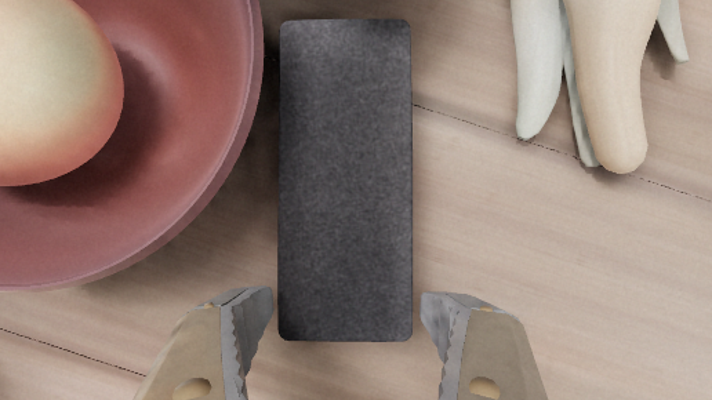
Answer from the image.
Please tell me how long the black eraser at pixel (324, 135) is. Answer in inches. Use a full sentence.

Along its longest axis, the black eraser at pixel (324, 135) measures 4.8 inches.

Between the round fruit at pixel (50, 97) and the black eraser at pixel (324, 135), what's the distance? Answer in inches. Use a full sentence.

The 3D distance between the round fruit at pixel (50, 97) and the black eraser at pixel (324, 135) comes to 3.5 inches.

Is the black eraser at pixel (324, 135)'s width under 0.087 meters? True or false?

True.

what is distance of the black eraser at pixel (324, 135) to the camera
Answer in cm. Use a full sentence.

Looking through the camera, the black eraser at pixel (324, 135) is about 16.6 centimeters away.

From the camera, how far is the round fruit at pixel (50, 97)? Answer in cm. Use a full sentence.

The round fruit at pixel (50, 97) is at a depth of 13.6 centimeters.

